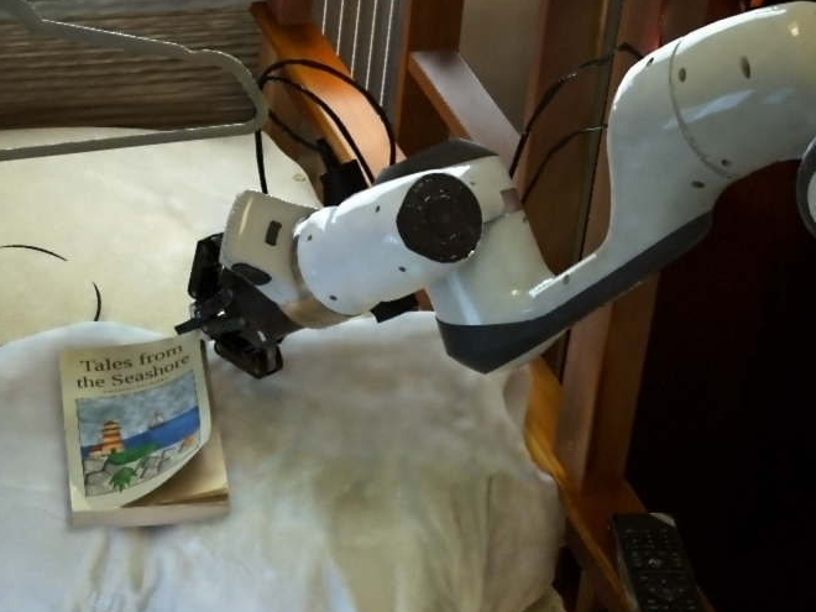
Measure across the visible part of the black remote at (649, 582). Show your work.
Physical span ≈ 5.9 cm
Edge pixels: (624, 590), (691, 570)
Apparent span = sqrt((691 - 624)^2 + (590 - 570)^2) = 70 px
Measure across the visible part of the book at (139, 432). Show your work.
Physical span ≈ 12.4 cm
Edge pixels: (65, 442), (217, 422)
Apparent span = sqrt((217 - 65)^2 + (442 - 422)^2) = 153 px
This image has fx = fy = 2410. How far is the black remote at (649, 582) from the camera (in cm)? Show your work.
Depth = focal length * physical span / apparent span = 2410 * 5.9 / 70 = 203.1 cm
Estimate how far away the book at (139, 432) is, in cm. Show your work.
Depth = focal length * physical span / apparent span = 2410 * 12.4 / 153 = 195.3 cm
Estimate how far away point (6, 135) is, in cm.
281.1
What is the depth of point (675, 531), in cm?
201.5
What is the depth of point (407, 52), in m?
2.601
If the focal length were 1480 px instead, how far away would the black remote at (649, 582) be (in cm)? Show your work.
Depth = focal length * physical span / apparent span = 1480 * 5.9 / 70 = 124.7 cm
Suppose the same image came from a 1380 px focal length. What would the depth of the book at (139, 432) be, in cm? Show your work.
Depth = focal length * physical span / apparent span = 1380 * 12.4 / 153 = 111.8 cm
